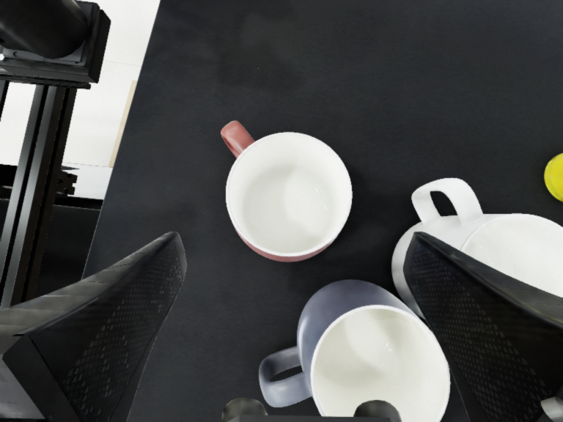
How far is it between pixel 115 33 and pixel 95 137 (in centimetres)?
45.5

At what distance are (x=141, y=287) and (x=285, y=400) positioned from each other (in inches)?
5.24

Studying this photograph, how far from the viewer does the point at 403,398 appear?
0.611ft

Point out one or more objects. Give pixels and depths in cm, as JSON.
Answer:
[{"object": "red cup", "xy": [295, 196], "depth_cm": 25.1}]

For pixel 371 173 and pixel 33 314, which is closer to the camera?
pixel 33 314

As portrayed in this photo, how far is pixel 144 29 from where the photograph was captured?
1113mm

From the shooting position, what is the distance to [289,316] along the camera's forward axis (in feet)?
0.799

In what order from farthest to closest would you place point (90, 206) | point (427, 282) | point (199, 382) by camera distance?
1. point (90, 206)
2. point (199, 382)
3. point (427, 282)

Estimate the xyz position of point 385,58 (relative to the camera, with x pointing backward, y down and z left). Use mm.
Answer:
(-269, -155, -106)

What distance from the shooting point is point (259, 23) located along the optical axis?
278 millimetres

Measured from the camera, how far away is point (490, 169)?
25.4 cm

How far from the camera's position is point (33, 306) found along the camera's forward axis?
2.48 inches

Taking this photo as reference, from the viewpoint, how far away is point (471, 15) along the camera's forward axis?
27.2 cm

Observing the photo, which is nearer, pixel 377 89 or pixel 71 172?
pixel 377 89

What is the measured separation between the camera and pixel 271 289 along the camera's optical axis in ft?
0.809

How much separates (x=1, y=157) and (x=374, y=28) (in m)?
1.453

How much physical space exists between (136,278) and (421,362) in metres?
0.199

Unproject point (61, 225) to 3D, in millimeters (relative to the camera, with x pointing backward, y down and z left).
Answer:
(-567, 30, 468)
